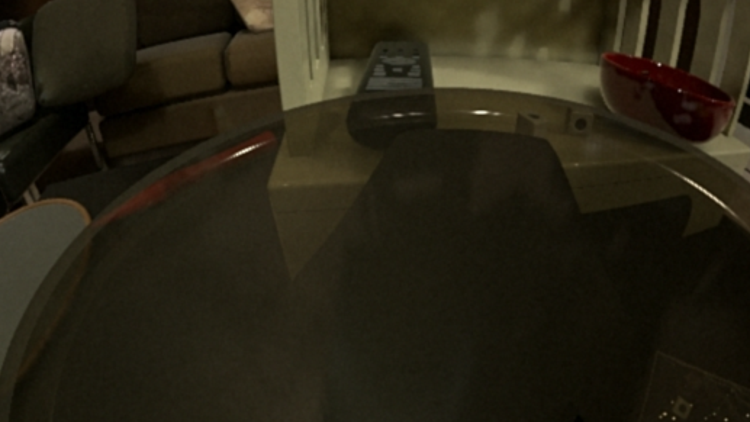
In which direction and by how much should the end effector translate sideways to align with the spot at (328, 81) (inches)? Tell me briefly. -> 2.5 in left to line up with the spot at (328, 81).
What's the along-axis gap between the gripper tips and the spot at (328, 81) (inches)? Tell me briefly. -> 9.2 in in the pointing direction.
wrist view, fingers at the spot at (328, 81), up or down? Tell me briefly. -> Needs to go up.
